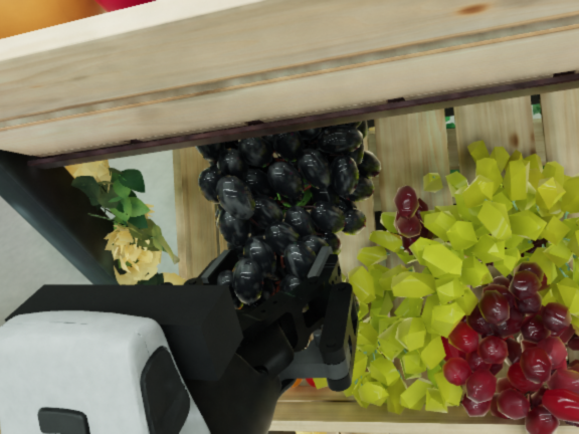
Input: Checking: how far is point (242,227) from my camera right now?
Output: 36.7 cm.
Input: is point (183,231) behind point (216,279) depth-wise
Output: Yes.
Input: Which one's further back, point (371,255) or point (281,118)?
Output: Point (371,255).
Input: Please tell me the depth of point (40,212) as seen from the camera.
Output: 37.2 cm.
Input: Looking at this photo, what's the depth of point (302,80)?
Output: 24.8 cm.
